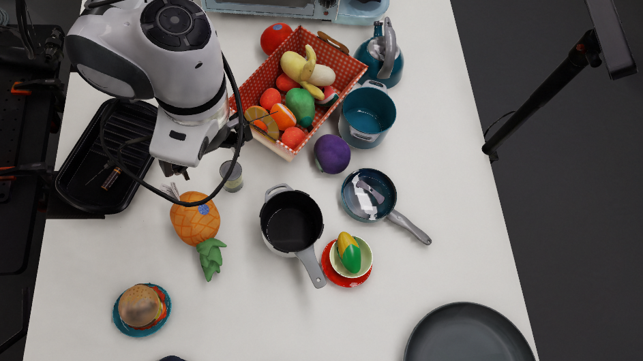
1. Pick the nearer of the toy hamburger at x=149, y=301 and the black pot at x=296, y=214. Reply in plain English.
The toy hamburger is closest.
2. In this photo, does the spot at pixel x=492, y=337 lie less than 180 centimeters from the point the shot was taken from?
Yes.
3. How far is the stuffed pineapple at x=206, y=224 from me, looking through this camera? Reply in plain English.
Somewhere near 83.6 centimeters.
4. Measure the straight-line distance from the black pot at x=296, y=214 to the teal pot at x=361, y=129. Reply in plain English.
Roughly 25.4 centimeters.
5. Depth comparison between the spot at pixel x=110, y=295 and the teal pot at x=361, y=129: which is farther? Reply in plain English.
the teal pot at x=361, y=129
6. Work out how far the spot at pixel x=350, y=43 is from the camera's viewpoint. Reply in plain English.
Roughly 113.0 centimeters from the viewpoint.
